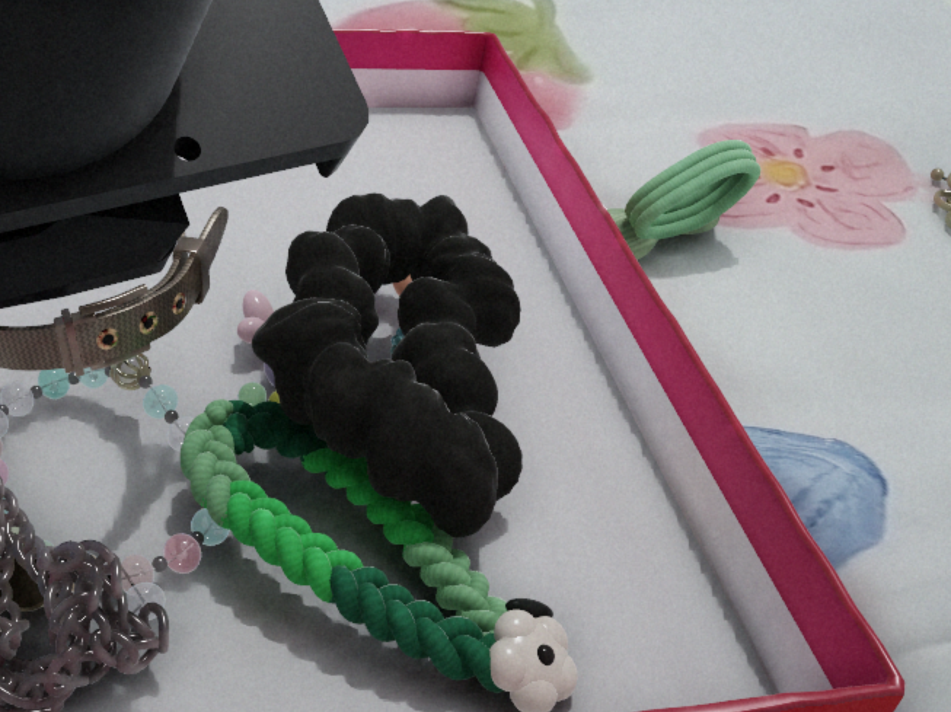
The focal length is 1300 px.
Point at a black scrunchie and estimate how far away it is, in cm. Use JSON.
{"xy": [313, 338], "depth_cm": 27.2}
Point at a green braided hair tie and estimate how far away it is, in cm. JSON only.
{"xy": [536, 661], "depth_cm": 24.1}
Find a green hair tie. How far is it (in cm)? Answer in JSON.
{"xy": [691, 179], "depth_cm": 37.8}
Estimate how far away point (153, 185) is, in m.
0.18
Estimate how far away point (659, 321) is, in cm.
31.4
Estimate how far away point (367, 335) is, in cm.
29.3
